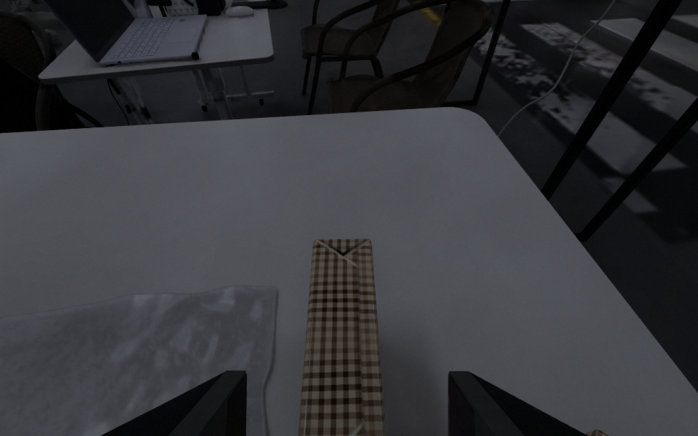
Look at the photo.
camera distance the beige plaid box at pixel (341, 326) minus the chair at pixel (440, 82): -106.9 centimeters
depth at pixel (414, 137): 41.6 centimeters
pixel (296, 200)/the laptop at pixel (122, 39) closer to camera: Pixel (296, 200)
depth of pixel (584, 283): 26.5 centimeters
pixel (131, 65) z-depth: 83.4 centimeters
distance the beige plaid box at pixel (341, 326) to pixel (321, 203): 21.4 centimeters
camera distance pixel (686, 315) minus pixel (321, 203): 74.2 centimeters
